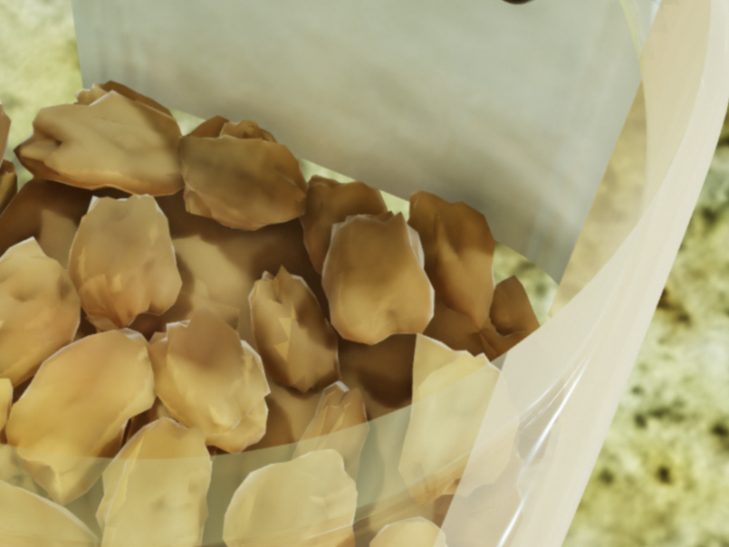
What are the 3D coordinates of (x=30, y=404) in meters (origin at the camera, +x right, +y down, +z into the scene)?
(-0.051, 0.020, 0.273)

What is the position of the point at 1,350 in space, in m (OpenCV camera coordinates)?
(-0.057, 0.012, 0.279)

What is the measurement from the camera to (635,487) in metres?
0.330

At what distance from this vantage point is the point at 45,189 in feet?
0.997

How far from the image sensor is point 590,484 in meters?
0.330

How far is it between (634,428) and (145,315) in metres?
0.100

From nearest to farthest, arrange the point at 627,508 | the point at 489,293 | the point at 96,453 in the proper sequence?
the point at 96,453 → the point at 489,293 → the point at 627,508

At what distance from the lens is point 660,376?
13.40 inches

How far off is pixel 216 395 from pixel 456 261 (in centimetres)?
5.0

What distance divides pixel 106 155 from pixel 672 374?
118 millimetres

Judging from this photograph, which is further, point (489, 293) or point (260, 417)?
point (489, 293)

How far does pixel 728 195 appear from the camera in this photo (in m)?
0.359

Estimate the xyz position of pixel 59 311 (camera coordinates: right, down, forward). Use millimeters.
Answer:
(-49, 6, 283)

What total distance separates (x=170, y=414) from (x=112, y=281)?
0.024 m

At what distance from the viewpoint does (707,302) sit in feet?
1.142

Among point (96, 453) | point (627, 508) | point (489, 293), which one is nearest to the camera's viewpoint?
point (96, 453)

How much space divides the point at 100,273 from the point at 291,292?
0.031 meters

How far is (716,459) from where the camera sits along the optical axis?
0.334 m

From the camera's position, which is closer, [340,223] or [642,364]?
[340,223]

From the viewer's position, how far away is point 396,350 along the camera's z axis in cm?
29.6

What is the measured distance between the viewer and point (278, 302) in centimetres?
29.1

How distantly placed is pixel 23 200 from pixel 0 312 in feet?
0.098

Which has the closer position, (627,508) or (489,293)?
(489,293)
